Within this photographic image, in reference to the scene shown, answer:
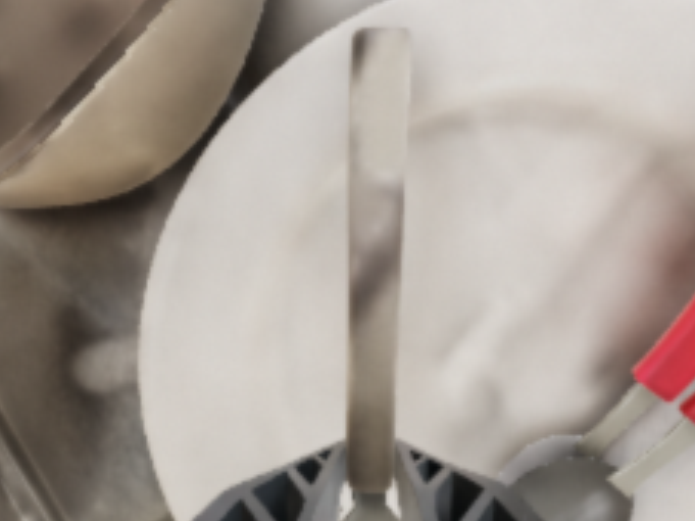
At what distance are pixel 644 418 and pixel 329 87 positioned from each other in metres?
0.15

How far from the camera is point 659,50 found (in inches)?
5.07

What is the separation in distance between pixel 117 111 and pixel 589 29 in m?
0.13

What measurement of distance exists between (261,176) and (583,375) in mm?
128

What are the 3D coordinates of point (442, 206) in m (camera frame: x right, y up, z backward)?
(0.034, 0.017, -0.159)

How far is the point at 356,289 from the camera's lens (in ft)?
0.33

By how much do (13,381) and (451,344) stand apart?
0.536 feet

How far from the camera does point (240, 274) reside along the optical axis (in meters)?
0.15

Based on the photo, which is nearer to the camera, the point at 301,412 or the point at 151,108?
the point at 151,108

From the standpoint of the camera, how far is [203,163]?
0.459ft

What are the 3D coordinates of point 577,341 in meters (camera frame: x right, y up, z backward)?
(0.082, -0.030, -0.158)

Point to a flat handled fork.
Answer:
[381, 130]

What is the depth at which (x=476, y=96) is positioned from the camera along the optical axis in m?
0.14

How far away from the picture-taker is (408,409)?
16.3cm

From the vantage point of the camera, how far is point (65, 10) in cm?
17.1

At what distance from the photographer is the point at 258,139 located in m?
0.14
